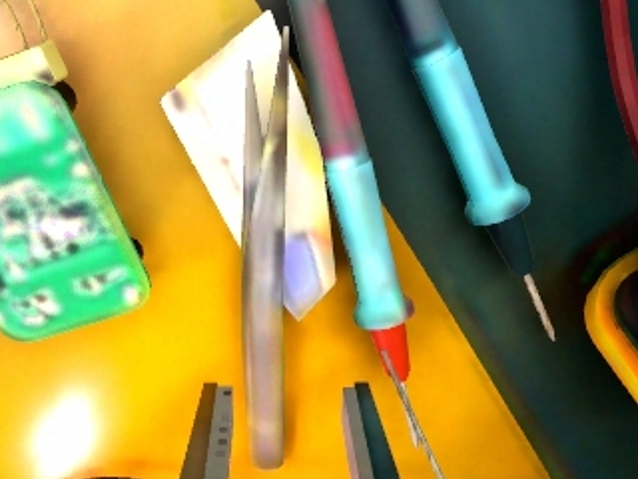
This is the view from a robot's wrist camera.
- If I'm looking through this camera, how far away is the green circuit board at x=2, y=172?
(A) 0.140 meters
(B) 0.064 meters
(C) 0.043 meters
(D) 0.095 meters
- (A) 0.140 meters
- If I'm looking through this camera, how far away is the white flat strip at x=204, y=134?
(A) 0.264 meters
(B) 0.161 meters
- (B) 0.161 meters
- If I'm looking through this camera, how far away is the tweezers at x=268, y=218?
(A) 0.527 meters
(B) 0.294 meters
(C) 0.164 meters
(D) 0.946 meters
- (C) 0.164 meters
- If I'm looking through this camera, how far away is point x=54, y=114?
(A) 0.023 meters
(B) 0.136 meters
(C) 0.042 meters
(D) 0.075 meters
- (B) 0.136 meters
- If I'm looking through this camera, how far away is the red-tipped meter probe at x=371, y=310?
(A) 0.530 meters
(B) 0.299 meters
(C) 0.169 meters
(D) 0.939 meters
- (C) 0.169 meters
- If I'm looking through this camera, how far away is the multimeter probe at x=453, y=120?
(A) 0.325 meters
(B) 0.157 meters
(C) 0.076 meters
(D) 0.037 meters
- (B) 0.157 meters
